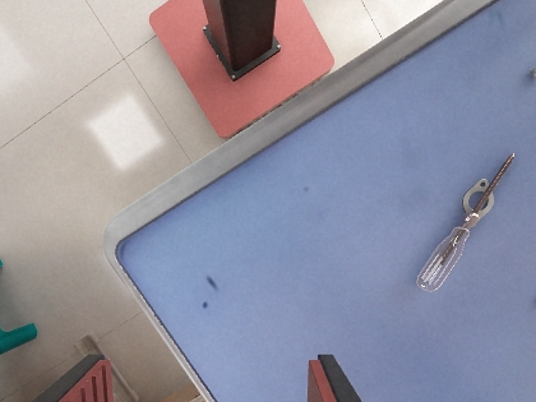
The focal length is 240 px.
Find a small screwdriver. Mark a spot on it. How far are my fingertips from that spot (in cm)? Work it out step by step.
Where the fingertips would meet: pixel (212, 384), depth: about 7.4 cm
Small screwdriver: pixel (437, 276), depth: about 16.0 cm
Forward = object depth - fingertip depth = 16.0 - 7.4 = 8.6 cm
Right of the fingertips: about 13.4 cm
Down from the fingertips: about -1.8 cm
Straight-line distance = sqrt(forward^2 + right^2 + down^2) = sqrt(8.6^2 + 13.4^2 + (-1.8)^2) = 16.0 cm
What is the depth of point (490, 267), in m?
0.173
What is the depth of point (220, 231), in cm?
17.2
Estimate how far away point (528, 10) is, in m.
0.154
